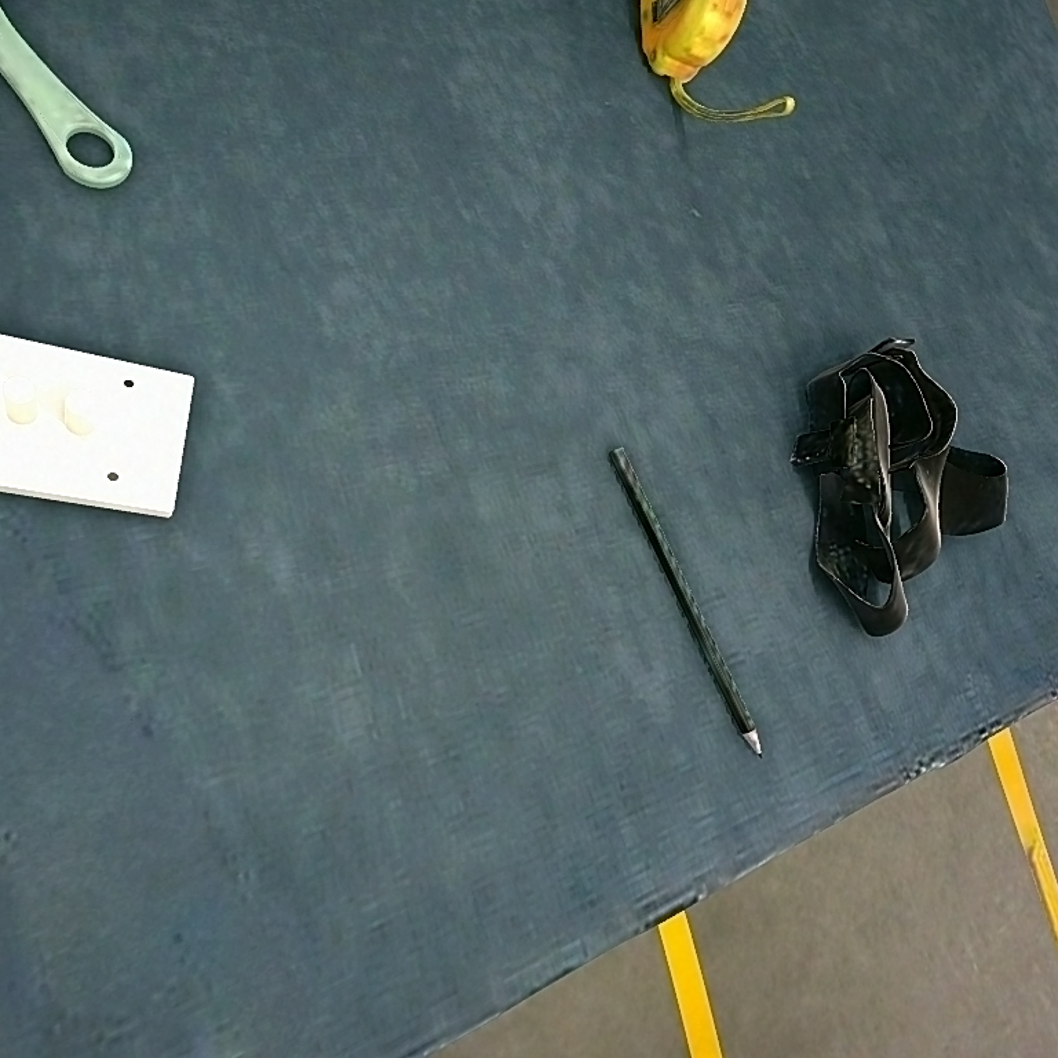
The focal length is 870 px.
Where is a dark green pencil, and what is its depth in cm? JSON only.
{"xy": [649, 524], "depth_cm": 45.4}
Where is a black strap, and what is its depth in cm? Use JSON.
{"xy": [907, 408], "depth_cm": 53.5}
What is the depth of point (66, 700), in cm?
32.8
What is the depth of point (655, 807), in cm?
42.7
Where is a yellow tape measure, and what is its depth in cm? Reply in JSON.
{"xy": [695, 30], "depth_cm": 49.9}
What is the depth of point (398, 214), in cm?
43.7
